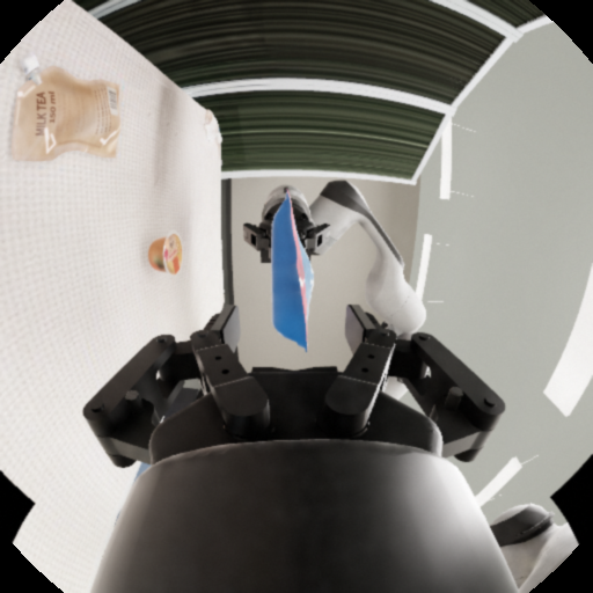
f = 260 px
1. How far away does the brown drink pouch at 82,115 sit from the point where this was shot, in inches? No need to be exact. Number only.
7
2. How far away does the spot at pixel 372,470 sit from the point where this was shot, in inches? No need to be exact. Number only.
1
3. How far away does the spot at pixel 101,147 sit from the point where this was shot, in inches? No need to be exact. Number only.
9
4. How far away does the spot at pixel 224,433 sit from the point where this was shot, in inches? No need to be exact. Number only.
2
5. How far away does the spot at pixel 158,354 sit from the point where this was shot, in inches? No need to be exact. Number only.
4
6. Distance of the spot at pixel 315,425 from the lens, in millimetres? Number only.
64
